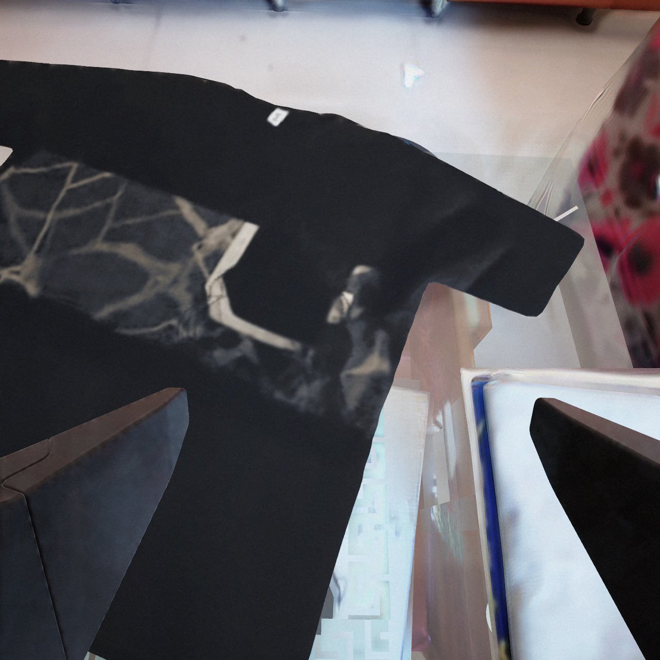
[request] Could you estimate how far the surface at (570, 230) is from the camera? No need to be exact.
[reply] roughly 20 inches
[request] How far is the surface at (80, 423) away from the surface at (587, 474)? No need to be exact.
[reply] roughly 16 inches
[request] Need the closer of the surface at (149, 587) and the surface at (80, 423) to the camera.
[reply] the surface at (149, 587)
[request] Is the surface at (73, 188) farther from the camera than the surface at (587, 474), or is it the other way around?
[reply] the surface at (73, 188)
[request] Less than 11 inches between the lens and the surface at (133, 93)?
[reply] no
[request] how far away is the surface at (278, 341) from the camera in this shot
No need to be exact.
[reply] roughly 17 inches
